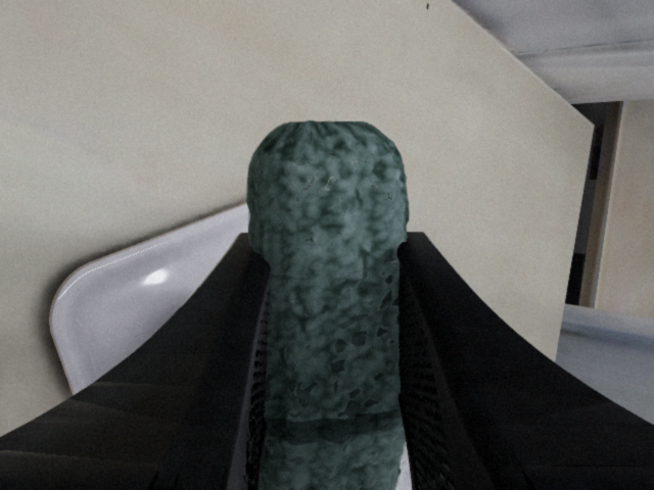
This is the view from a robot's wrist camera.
Prompt: Compute the depth of pixel column 389, row 484 in camera coordinates. Use cm.
Response: 11.8

Prompt: I'm trying to figure out if pixel column 8, row 387 or pixel column 464, row 424 is closer to the camera. Which?
Response: pixel column 464, row 424

Prompt: From the camera, how far is pixel column 291, row 8 in cm?
Response: 42.6

Prompt: Compute the depth of pixel column 12, row 221 in camera coordinates. Use cm.
Response: 30.6

Prompt: distance camera pixel column 436, row 409
Use cm.
Response: 7.7

Prompt: What is the distance between the camera and pixel column 587, row 139 in cm?
Response: 85.0

